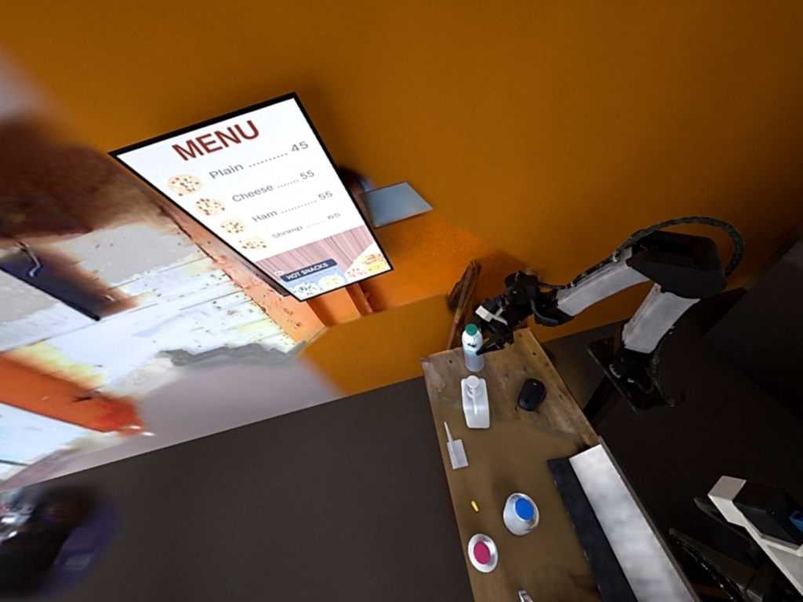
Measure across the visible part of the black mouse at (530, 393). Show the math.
Actual size ≈ 9.0 cm
Edges: (523, 408), (537, 380)
Size in the image = √((537 - 523)² + (408 - 380)²) = 31 px
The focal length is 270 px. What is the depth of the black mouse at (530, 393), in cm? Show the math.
Depth = focal length · actual size / size in the image = 270 · 9.0 / 31 = 78.4 cm
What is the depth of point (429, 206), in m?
1.13
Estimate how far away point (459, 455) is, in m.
0.70
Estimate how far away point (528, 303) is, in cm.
68.4
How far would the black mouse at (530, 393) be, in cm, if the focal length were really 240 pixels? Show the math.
Depth = focal length · actual size / size in the image = 240 · 9.0 / 31 = 69.7 cm
